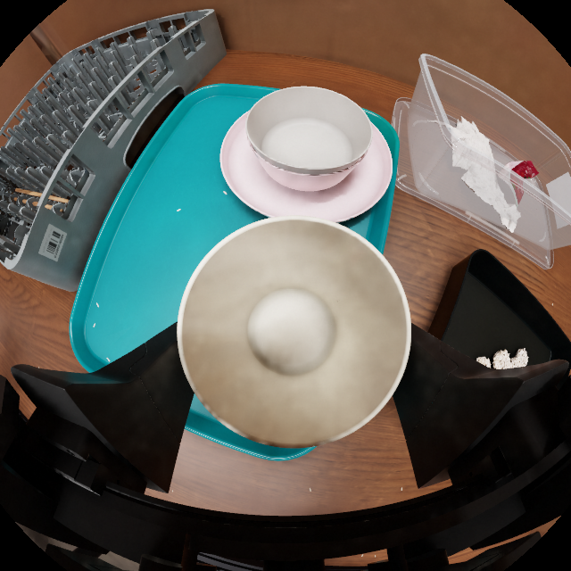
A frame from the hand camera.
3D distance between the pale pink bowl at <293, 182> and the clear plastic container at <540, 260>:
38.4 cm
the clear plastic container at <540, 260> range from camera:
23.2 cm
the spot at pixel <260, 250>-the grey dishwasher rack at <62, 234> closer to camera:
the spot at pixel <260, 250>
